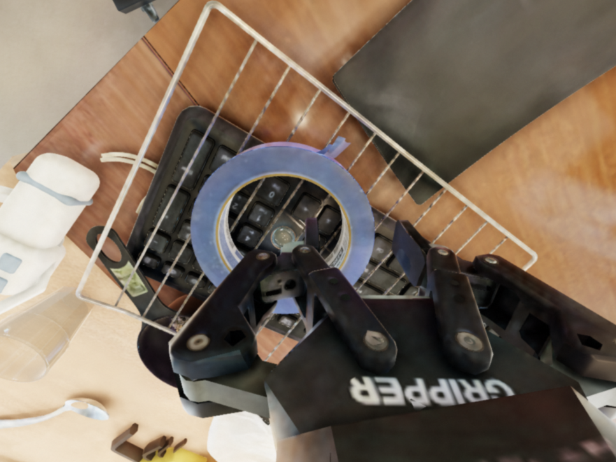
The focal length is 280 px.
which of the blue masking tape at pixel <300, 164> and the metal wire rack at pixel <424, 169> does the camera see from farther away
metal wire rack

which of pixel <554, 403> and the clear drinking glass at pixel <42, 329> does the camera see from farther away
clear drinking glass at pixel <42, 329>

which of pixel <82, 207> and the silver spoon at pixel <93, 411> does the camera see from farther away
silver spoon at pixel <93, 411>

